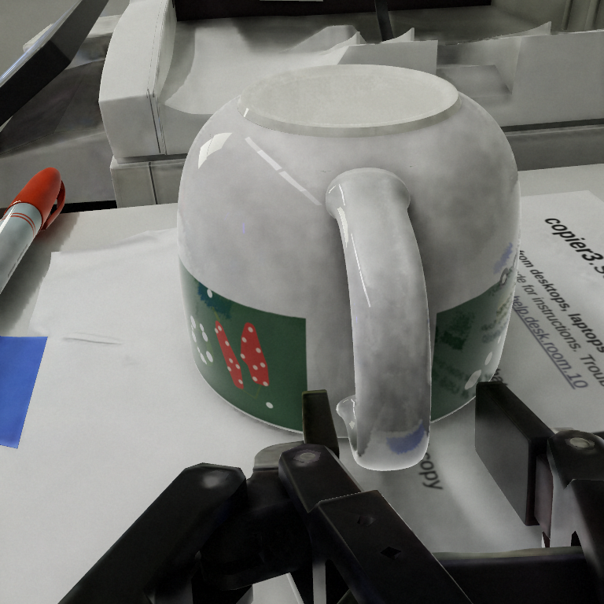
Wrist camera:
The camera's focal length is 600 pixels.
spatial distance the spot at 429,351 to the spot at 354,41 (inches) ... 9.9
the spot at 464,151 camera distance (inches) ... 6.4
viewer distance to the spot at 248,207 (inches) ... 6.3
